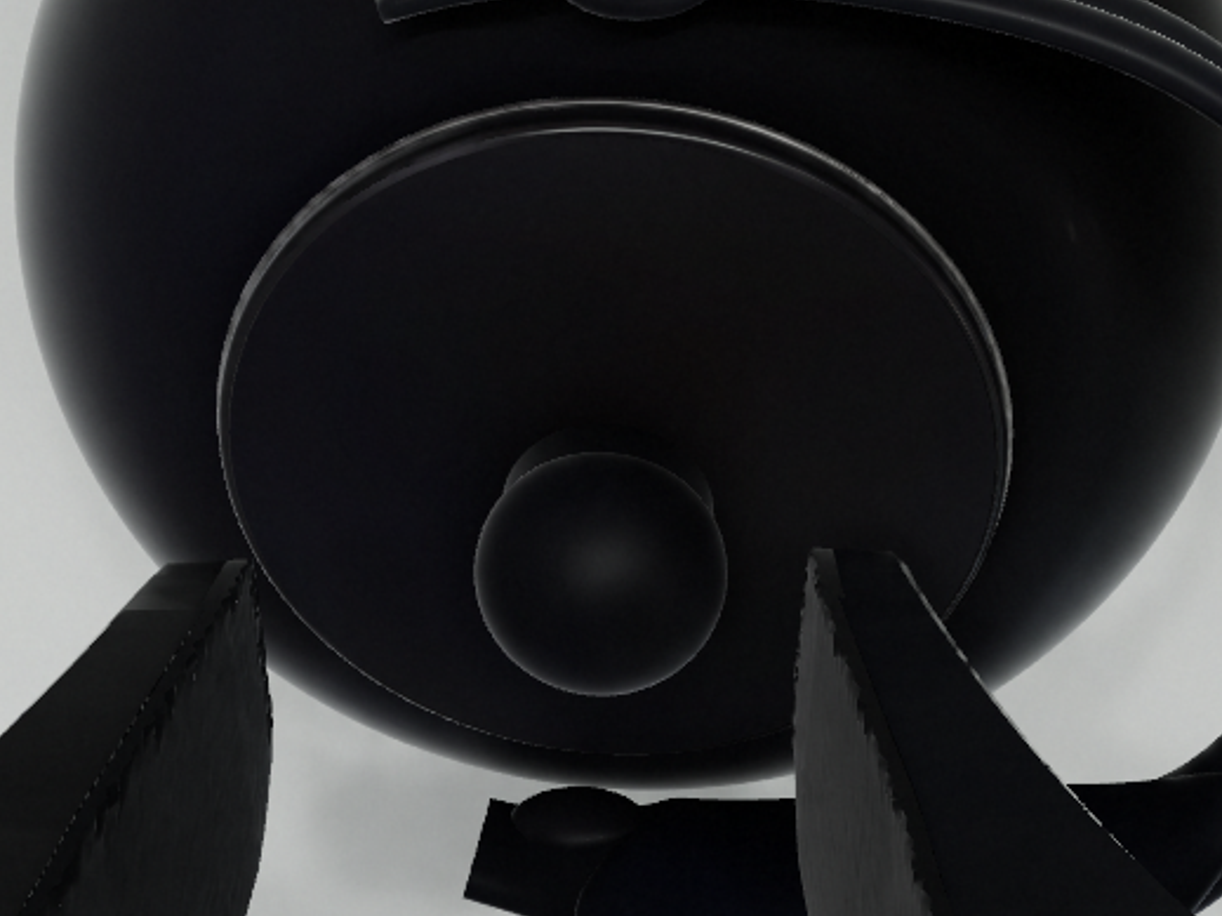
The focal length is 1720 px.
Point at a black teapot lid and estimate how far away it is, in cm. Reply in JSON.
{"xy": [516, 436], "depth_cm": 15.1}
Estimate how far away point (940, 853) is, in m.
0.089
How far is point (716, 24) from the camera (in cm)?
13.7
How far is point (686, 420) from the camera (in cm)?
14.9
